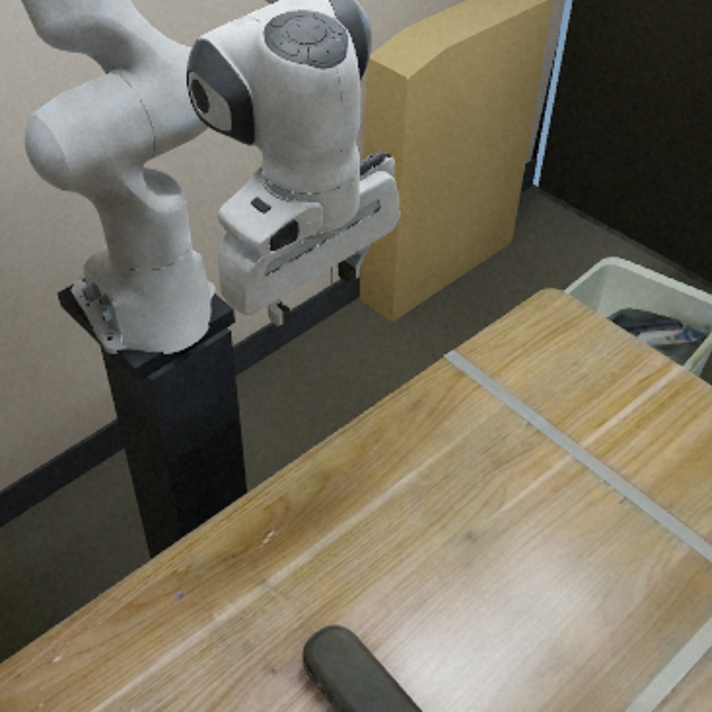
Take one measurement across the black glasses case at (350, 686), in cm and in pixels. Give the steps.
Real size: about 6.4 cm
Opposite edges: (330, 704), (379, 662)
Size in pixels = sqrt((379 - 330)^2 + (704 - 662)^2) = 65 px
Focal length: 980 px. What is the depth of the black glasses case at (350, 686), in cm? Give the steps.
Distance = focal length * real size / size in pixels = 980 * 6.4 / 65 = 96.5 cm
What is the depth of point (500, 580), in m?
1.090
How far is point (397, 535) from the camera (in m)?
1.137
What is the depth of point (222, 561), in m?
1.125
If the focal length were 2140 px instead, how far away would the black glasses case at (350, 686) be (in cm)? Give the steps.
Distance = focal length * real size / size in pixels = 2140 * 6.4 / 65 = 210.7 cm
